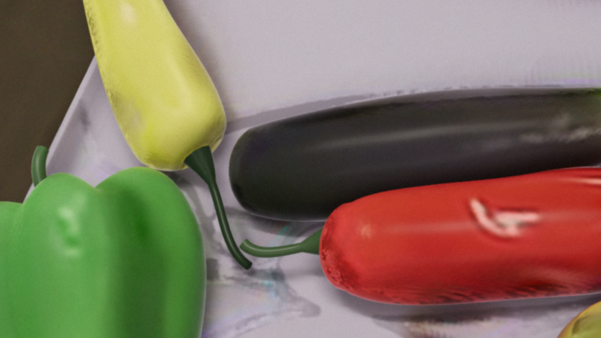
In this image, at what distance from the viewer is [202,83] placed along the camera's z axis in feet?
0.922

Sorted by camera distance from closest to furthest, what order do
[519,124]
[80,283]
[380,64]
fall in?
[80,283]
[519,124]
[380,64]

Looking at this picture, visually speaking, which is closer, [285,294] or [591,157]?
[591,157]

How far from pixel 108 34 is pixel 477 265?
16.0cm

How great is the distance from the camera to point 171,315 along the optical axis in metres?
0.234

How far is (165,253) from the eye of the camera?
236mm

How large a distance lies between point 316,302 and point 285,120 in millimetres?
65

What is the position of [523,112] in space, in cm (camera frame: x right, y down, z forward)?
(7.1, -1.8, 24.2)

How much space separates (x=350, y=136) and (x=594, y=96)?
80mm

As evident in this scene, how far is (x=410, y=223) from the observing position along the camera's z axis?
23.4 centimetres

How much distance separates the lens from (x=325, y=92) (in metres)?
0.296

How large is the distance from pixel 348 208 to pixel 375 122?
30 mm

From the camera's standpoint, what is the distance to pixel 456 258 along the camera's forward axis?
0.752 ft

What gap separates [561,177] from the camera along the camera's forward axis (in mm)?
233

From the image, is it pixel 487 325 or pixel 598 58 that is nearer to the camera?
pixel 487 325

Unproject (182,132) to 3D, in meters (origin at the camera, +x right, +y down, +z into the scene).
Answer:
(-0.042, -0.013, 0.272)

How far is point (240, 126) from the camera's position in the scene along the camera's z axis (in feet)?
0.981
